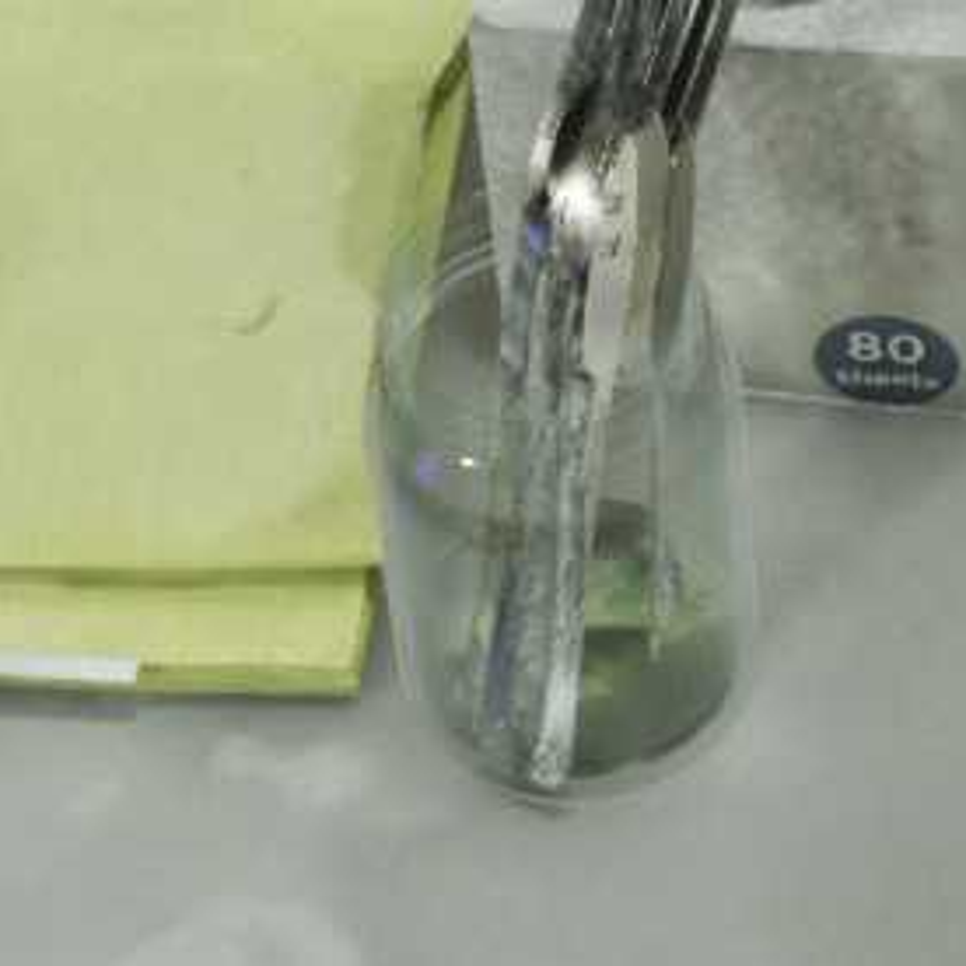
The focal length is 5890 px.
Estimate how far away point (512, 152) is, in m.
1.309
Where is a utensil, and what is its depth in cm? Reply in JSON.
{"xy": [607, 299], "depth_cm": 120.8}
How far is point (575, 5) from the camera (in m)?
1.279
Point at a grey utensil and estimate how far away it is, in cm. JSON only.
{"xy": [666, 295], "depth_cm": 122.2}
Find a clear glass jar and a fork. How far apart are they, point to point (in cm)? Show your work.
Clear glass jar: pixel (579, 680), depth ≈ 126.7 cm
Fork: pixel (617, 89), depth ≈ 122.9 cm
Offset across the image ≈ 12.3 cm
Depth offset = 126.7 − 122.9 = 3.8 cm
Distance = √(offset across the image² + depth offset²) = √(12.3² + 3.8²) = 12.9 cm
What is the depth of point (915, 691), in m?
1.328
